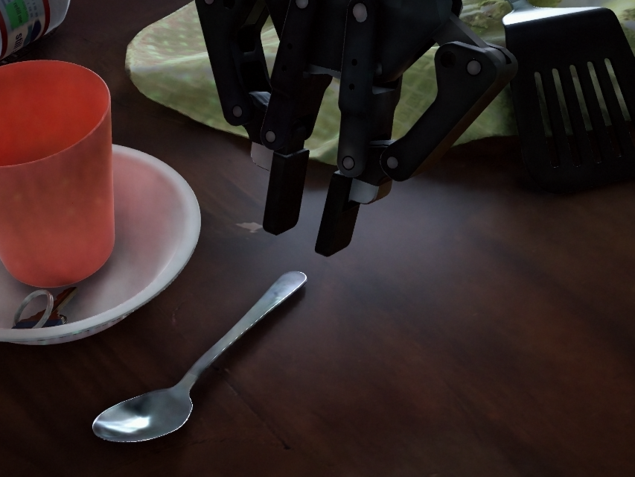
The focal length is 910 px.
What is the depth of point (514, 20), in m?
0.491
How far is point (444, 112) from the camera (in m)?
0.334
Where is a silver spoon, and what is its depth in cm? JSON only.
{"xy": [156, 416], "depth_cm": 37.1}
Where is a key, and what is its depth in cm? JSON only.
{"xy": [45, 320], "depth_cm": 38.1}
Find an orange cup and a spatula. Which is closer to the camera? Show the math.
Orange cup: pixel (27, 150), depth ≈ 43.7 cm
Spatula: pixel (578, 42), depth ≈ 48.7 cm
Compare the depths: 43.7 < 48.7
Answer: orange cup
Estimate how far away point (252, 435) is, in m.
0.364
